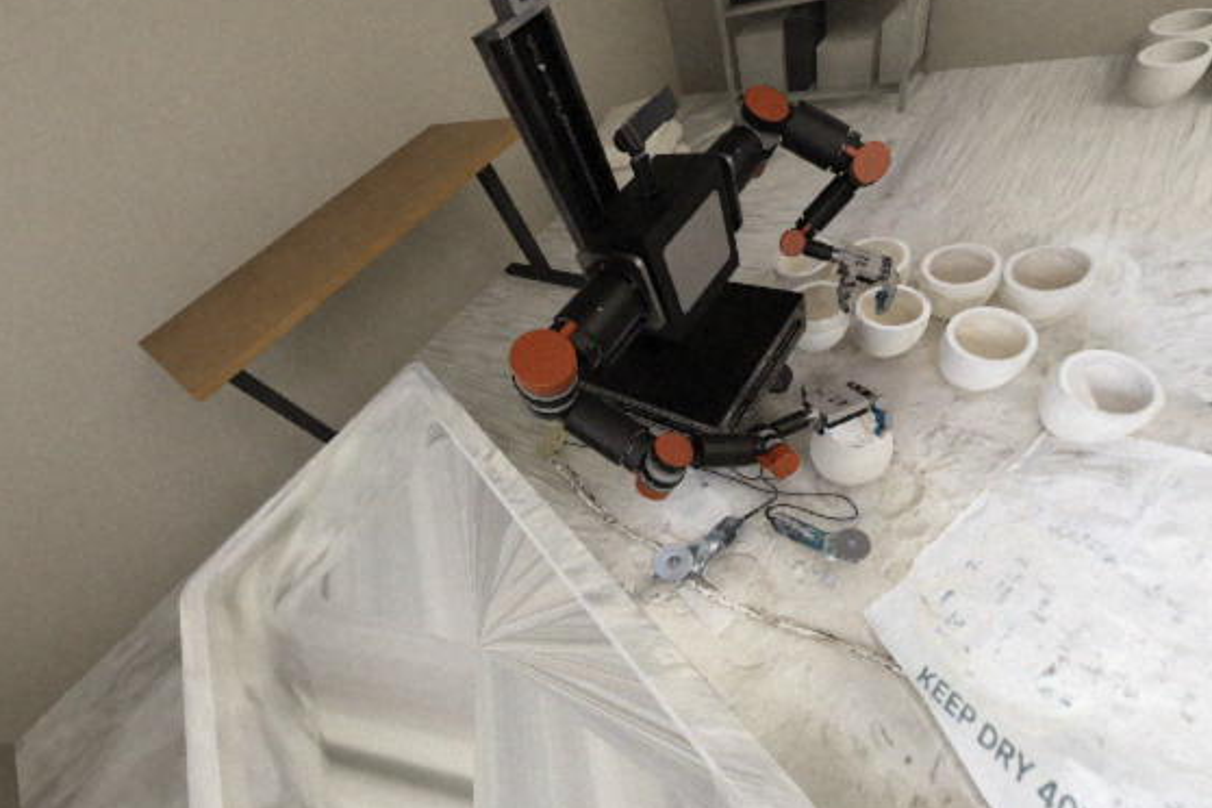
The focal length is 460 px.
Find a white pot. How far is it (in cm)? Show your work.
Pixel: (1113, 405)
Opposite edges: (1102, 349), (1102, 443)
Size in the image = 443 - 349 = 94 px
True size ≈ 24.4 cm
Depth = focal length * true size / size in the image = 460 * 24.4 / 94 = 119.4 cm
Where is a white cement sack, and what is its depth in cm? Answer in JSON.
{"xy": [1206, 691], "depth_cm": 89.9}
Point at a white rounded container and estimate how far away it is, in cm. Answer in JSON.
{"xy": [850, 468], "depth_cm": 127.0}
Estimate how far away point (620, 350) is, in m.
1.019
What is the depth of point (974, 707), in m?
0.982
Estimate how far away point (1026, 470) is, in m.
1.219
